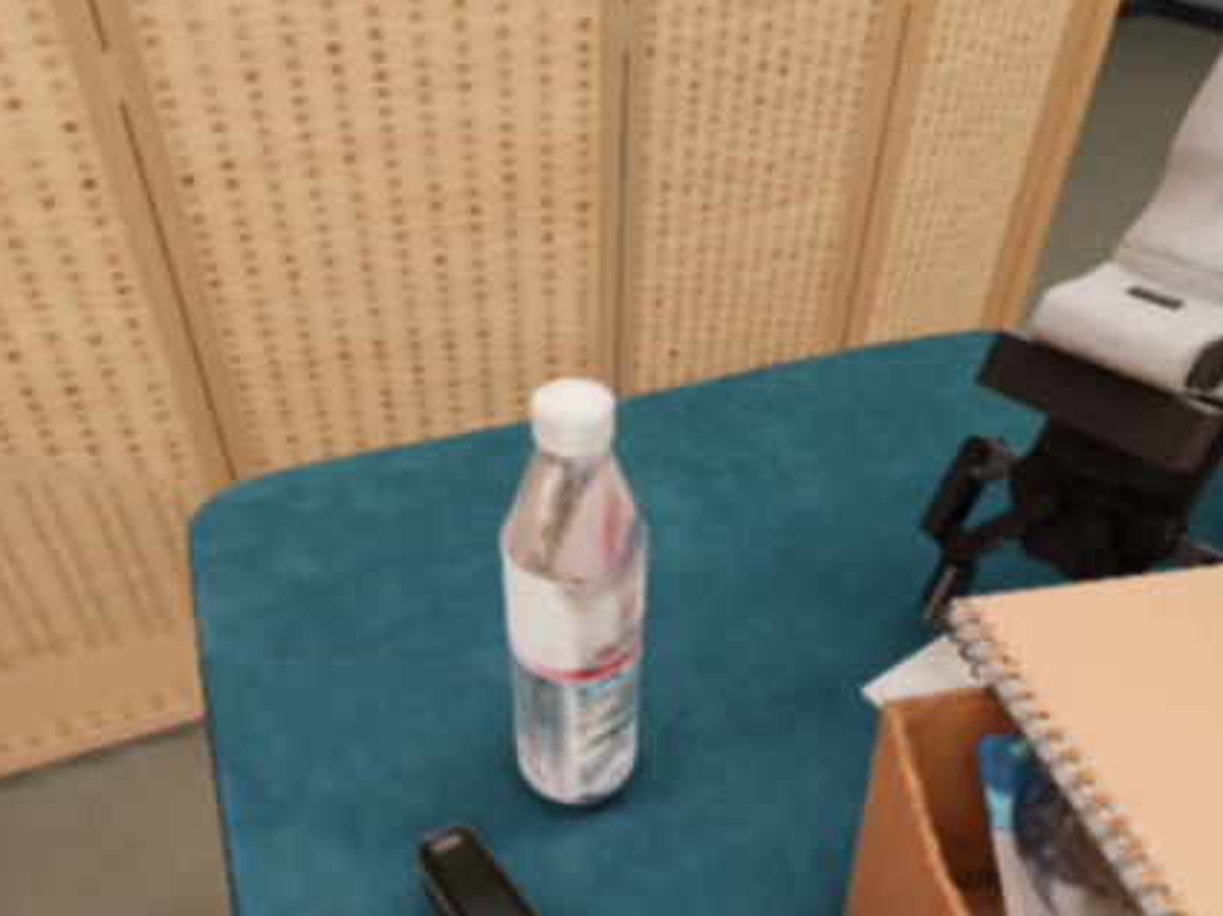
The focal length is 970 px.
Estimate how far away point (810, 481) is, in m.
0.698
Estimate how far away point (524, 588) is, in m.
0.401
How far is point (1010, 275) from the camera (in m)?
1.713
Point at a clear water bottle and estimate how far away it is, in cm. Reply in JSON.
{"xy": [556, 510], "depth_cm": 37.8}
